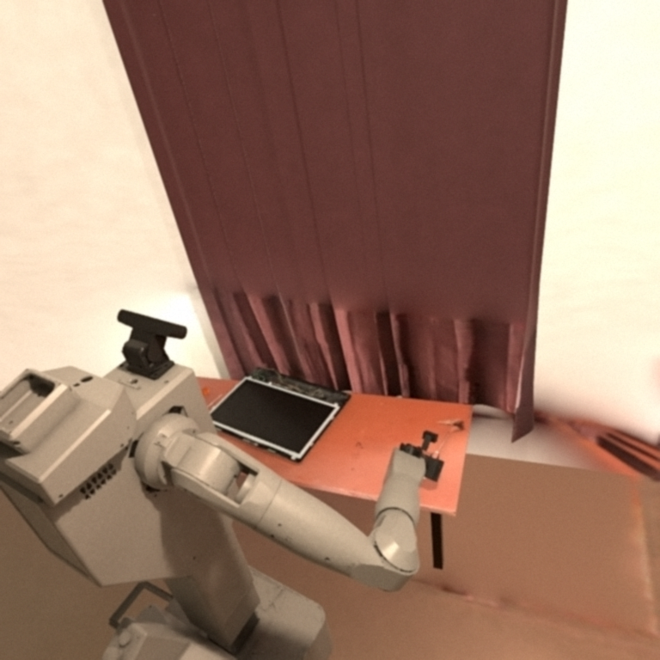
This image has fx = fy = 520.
Pick the farther one: the surface at (110, 537) or the surface at (231, 412). Answer in JSON. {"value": "surface at (231, 412)"}
Work out how far the surface at (300, 430) is from the camera's viewpoint. I need it in meters. No need to be exact. Answer in JSON. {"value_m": 1.9}
Compare the depth of the surface at (253, 434) and the surface at (33, 498). Which is farther? Answer in JSON. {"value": "surface at (253, 434)"}
camera to the surface at (305, 414) distance pls
I need it in meters. No need to be exact. Answer in JSON. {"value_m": 1.9}
